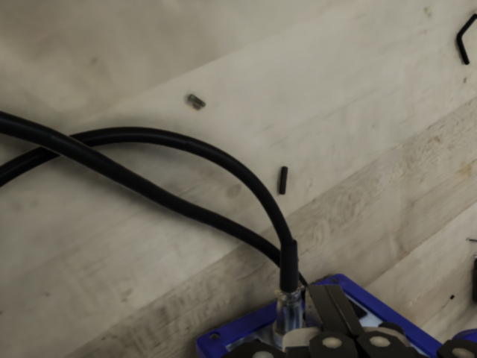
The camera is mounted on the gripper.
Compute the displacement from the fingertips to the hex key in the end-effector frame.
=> right by 0.105 metres; up by 0.121 metres; forward by 0.119 metres
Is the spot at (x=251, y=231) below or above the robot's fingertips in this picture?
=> above
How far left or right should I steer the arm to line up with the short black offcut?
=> left by 0.007 metres
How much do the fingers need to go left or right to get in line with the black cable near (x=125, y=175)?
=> left by 0.070 metres
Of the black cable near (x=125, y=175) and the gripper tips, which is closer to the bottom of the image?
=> the gripper tips
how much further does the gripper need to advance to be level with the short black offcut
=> 0.067 metres
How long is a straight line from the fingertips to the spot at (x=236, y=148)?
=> 0.080 metres
